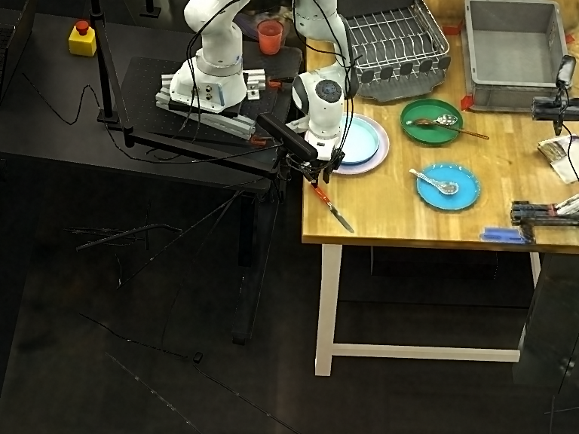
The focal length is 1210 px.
The silver spoon at 444,189 appears at a camera distance of 11 ft.
The scene depth at pixel 465,28 is 13 ft.
distance from the red plastic cup at 268,47 to the knife at 338,217 is roughly 2 ft
The nearer to the camera, of pixel 290,13 and the knife at 338,217, is the knife at 338,217.
Measured in 3D, the distance from pixel 465,28 to the silver spoon at 444,189 is 2 ft.
